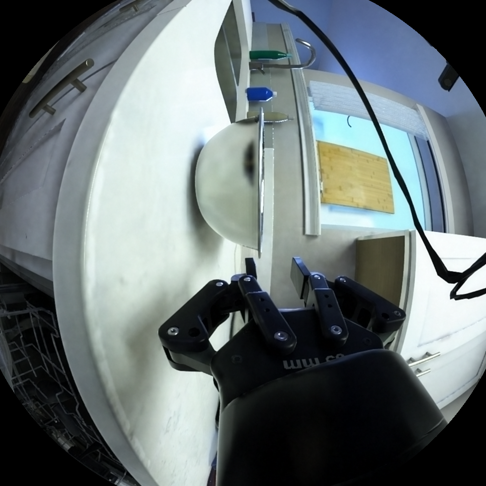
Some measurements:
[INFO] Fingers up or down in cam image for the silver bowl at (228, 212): Up
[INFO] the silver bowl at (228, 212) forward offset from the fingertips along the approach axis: 2.8 centimetres
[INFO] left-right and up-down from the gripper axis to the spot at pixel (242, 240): 2.7 centimetres to the left, then 1.0 centimetres up
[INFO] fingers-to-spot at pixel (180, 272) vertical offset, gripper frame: 1.1 centimetres down
